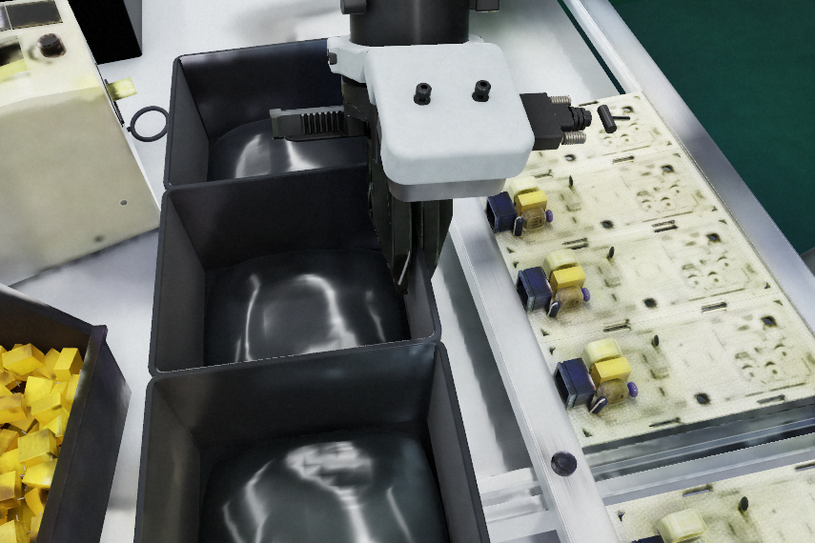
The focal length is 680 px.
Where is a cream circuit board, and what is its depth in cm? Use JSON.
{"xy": [608, 284], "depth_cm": 41.6}
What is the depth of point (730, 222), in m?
0.44
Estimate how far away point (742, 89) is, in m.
1.62
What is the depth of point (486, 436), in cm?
43.0
